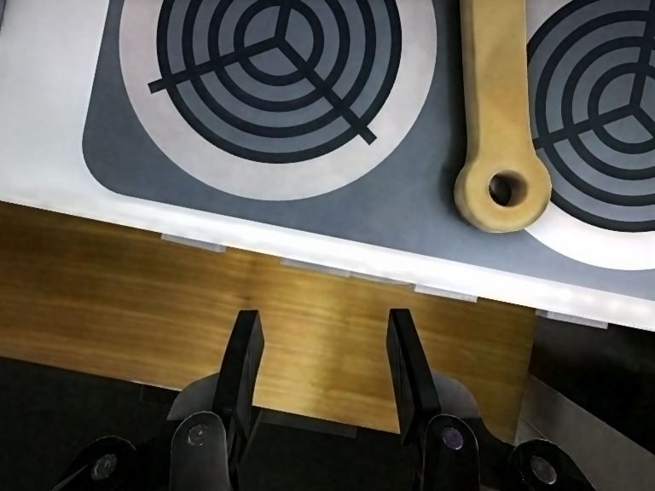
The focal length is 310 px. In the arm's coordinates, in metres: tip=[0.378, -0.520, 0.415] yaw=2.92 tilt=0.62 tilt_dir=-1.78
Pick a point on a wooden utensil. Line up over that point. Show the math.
Wooden utensil: pixel (502, 60)
Going straight down, the gripper lands at: (329, 259)
Error right in the picture: about 0.059 m
Error up in the picture: about 0.092 m
Picture right, in the arm's axes = (cos(yaw), sin(yaw)) = (cos(2.92), sin(2.92)) = (-0.976, 0.220)
Picture up, in the arm's axes = (-sin(yaw), cos(yaw)) = (-0.220, -0.976)
Move = error right * picture right + error up * picture up = 0.059 * (-0.976, 0.220) + 0.092 * (-0.220, -0.976) = (-0.078, -0.077) m
New position = tip + move = (0.378, -0.520) + (-0.078, -0.077) = (0.300, -0.597) m
Distance to move = sqrt((-0.078)^2 + (-0.077)^2) = 0.110 m
Lined up already (within 0.02 m)? 0.110 >= 0.02, so no
